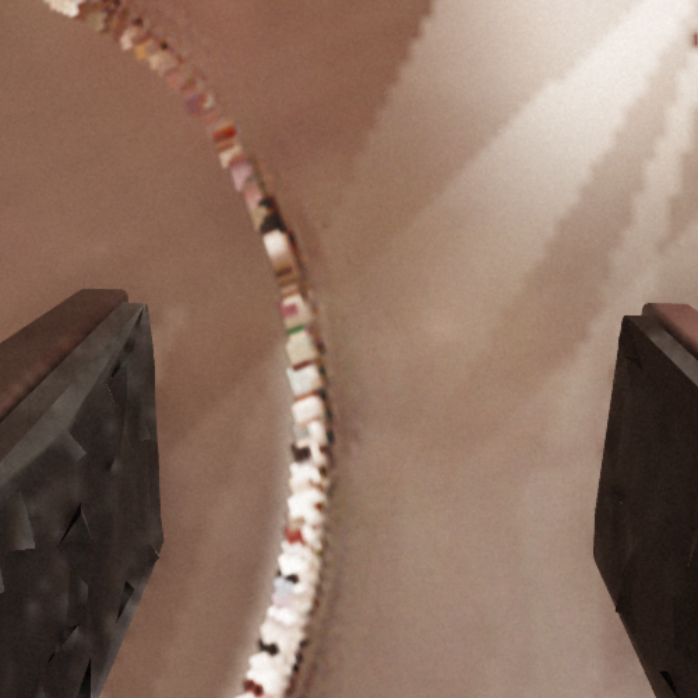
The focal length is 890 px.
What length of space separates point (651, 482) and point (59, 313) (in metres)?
0.05

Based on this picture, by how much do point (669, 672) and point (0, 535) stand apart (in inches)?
1.78

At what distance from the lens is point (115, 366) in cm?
6.7

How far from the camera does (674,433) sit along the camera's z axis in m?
0.06

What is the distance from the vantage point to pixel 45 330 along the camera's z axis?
0.214 ft

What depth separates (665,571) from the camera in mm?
62

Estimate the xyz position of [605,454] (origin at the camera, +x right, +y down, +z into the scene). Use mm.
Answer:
(23, 10, 80)

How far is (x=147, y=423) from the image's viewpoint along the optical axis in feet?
0.25

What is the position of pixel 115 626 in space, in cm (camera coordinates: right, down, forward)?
(-1.7, 2.1, 6.6)

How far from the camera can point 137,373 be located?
0.234ft

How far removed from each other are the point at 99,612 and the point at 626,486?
42 millimetres

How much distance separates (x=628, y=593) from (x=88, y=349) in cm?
4.6

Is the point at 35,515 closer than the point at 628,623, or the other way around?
the point at 35,515

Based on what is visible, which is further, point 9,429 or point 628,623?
point 628,623

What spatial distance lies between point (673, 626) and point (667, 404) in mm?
15

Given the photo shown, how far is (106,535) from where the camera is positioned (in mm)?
63

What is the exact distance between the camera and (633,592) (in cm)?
6.9

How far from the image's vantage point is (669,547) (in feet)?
0.20

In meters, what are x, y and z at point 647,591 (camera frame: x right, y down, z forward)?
(0.022, 0.018, 0.066)
